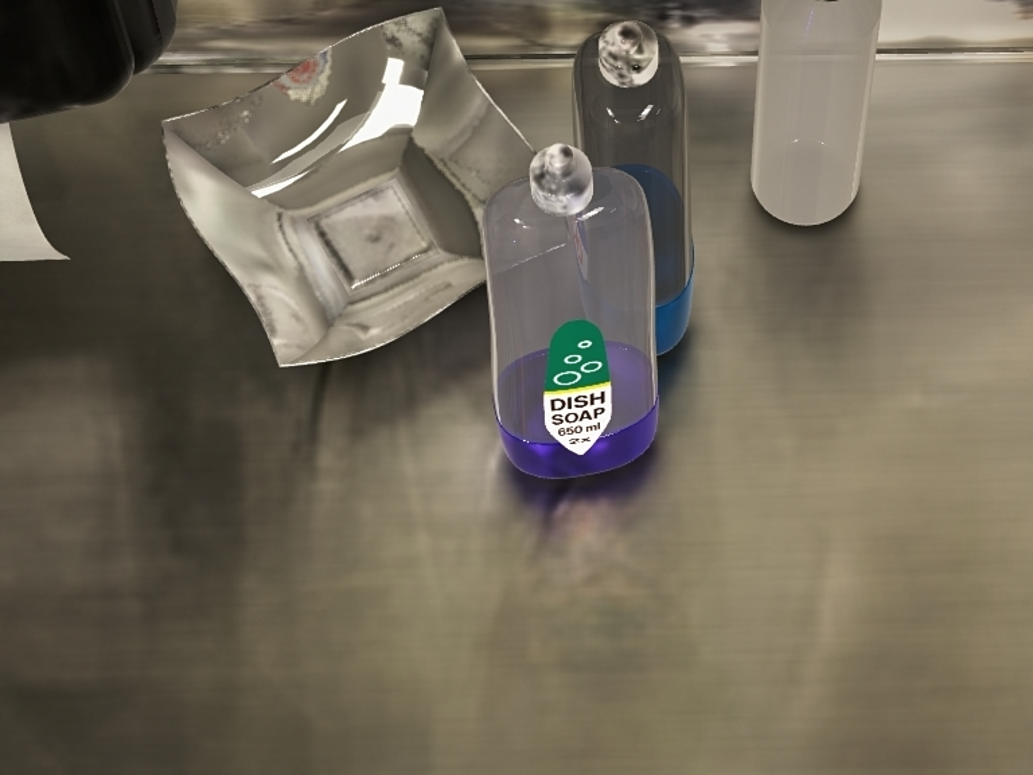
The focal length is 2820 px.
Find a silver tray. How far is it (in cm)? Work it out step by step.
Pixel: (414, 159)
Endpoints: (216, 258), (512, 123)
Size in the image = sqrt((512 - 216)^2 + (258 - 123)^2) = 325 px
Real size ≈ 17.6 cm
Distance from the camera = focal length * real size / size in the image = 2820 * 17.6 / 325 = 152.7 cm
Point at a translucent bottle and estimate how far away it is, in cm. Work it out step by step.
Pixel: (817, 58)
Endpoints: (754, 107), (867, 114)
Size in the image = sqrt((867 - 754)^2 + (114 - 107)^2) = 113 px
Real size ≈ 5.9 cm
Distance from the camera = focal length * real size / size in the image = 2820 * 5.9 / 113 = 147.2 cm
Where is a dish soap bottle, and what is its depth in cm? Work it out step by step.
Pixel: (544, 267)
Endpoints: (490, 328), (654, 317)
Size in the image = sqrt((654 - 490)^2 + (328 - 317)^2) = 164 px
Real size ≈ 8.0 cm
Distance from the camera = focal length * real size / size in the image = 2820 * 8.0 / 164 = 137.6 cm
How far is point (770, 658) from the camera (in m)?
1.438
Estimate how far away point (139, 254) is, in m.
1.557
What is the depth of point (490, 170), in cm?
154.1
